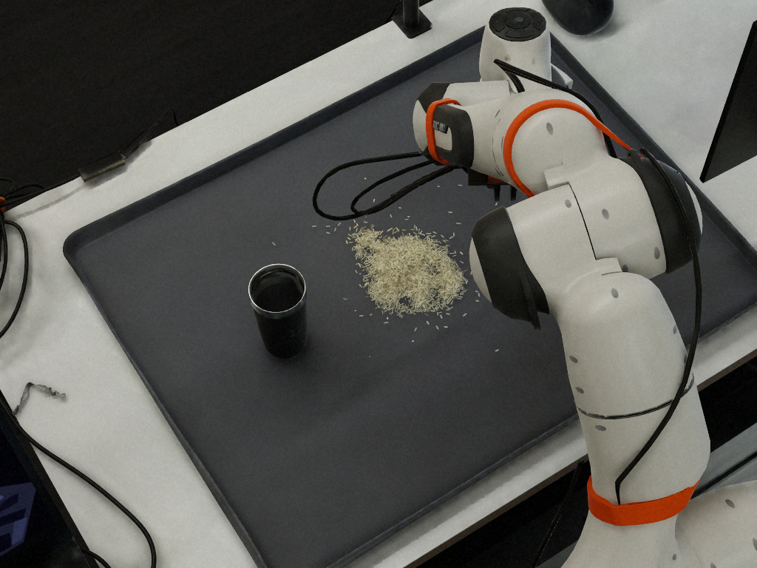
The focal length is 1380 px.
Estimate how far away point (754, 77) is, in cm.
168.7
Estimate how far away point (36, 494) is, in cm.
164.4
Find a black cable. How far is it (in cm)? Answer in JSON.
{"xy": [97, 487], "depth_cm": 176.2}
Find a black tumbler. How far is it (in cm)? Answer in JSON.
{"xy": [268, 293], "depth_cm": 181.3}
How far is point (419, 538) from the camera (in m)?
1.73
